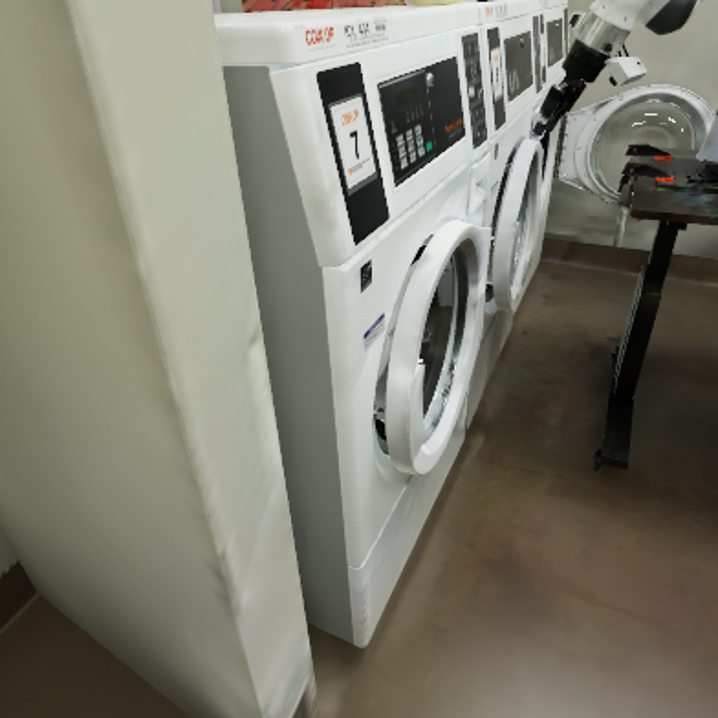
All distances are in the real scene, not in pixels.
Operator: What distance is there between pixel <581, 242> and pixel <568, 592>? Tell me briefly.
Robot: 1.874 meters
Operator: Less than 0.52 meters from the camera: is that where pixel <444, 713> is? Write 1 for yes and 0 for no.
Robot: 0
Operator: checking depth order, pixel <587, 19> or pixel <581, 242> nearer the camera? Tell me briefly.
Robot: It's pixel <587, 19>.
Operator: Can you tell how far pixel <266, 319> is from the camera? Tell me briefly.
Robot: 0.741 meters.
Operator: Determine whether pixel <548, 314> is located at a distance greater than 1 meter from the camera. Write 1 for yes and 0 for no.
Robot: 1
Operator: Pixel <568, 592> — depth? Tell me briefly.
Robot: The camera is 1.250 meters from pixel <568, 592>.
